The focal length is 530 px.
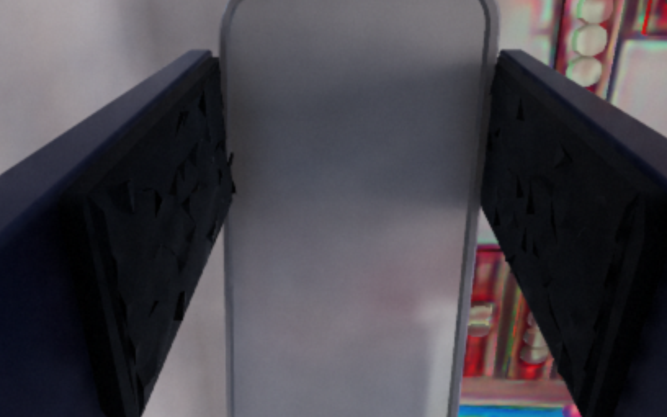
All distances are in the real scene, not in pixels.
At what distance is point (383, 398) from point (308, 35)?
7.7 centimetres

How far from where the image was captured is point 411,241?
3.81 inches

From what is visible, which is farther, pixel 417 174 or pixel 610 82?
pixel 610 82

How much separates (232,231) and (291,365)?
0.109 ft

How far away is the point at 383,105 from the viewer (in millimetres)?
85

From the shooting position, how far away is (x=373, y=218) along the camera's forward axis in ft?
0.311

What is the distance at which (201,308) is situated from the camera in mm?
189

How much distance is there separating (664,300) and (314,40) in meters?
0.058

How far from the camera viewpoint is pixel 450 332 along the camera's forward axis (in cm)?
10.7

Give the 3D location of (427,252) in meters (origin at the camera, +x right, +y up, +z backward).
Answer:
(0.017, -0.008, -0.098)

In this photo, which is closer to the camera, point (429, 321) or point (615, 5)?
point (429, 321)

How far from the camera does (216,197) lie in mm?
83

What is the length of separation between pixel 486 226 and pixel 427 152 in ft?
0.272

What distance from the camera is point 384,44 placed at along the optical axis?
0.080 metres

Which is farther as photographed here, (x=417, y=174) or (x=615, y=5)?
(x=615, y=5)

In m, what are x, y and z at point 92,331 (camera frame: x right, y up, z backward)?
(-0.020, -0.010, -0.047)

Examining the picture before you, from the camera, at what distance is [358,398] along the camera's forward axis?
116 mm

